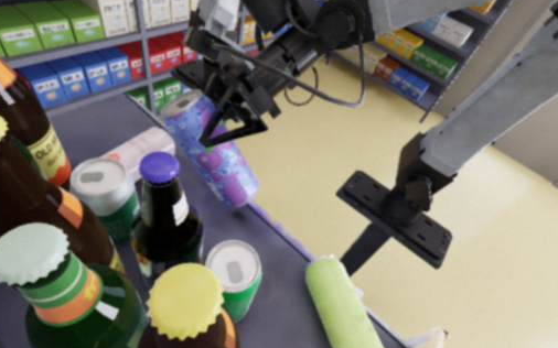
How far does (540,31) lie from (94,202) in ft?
1.683

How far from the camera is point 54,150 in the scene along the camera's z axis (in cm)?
38.0

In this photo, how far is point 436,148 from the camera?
1.288ft

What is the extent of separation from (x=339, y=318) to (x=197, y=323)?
0.956ft

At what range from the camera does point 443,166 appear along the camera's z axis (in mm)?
401

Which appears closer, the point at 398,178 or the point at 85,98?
the point at 398,178

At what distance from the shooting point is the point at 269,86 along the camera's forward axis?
0.379 metres

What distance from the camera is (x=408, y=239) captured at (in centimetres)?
50.4

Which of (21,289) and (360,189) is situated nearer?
(21,289)

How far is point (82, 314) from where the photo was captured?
185 mm

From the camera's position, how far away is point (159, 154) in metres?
0.243

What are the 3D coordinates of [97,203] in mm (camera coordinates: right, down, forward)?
(-202, 33, 336)

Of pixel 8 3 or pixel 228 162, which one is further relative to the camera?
pixel 8 3

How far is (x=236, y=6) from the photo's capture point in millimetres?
528

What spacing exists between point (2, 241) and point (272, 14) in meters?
0.338

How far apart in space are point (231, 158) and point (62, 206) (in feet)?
0.682

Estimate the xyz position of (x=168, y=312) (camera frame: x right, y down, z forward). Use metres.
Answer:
(-0.043, 0.054, 0.117)
